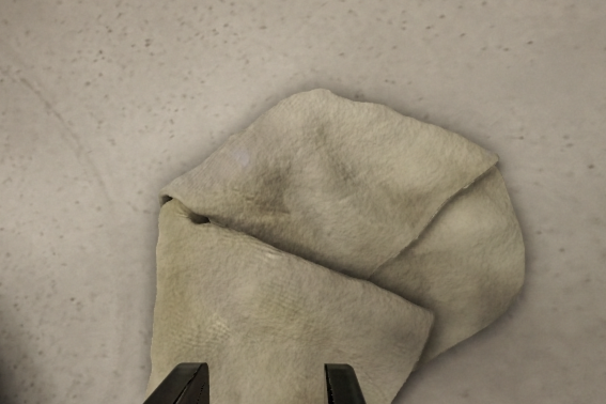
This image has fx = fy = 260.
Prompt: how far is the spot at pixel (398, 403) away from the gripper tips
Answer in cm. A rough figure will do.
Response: ~10 cm.

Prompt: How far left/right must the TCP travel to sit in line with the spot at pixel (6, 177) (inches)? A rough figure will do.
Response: 6 in left.

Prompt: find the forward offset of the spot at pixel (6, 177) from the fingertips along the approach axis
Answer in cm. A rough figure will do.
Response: ~7 cm.

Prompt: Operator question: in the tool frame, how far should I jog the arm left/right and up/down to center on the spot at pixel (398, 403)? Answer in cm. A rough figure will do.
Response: 6 cm right / 5 cm down.

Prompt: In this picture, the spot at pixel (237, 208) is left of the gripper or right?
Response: Left.

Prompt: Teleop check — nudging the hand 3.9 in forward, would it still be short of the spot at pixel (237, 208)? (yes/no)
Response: No.

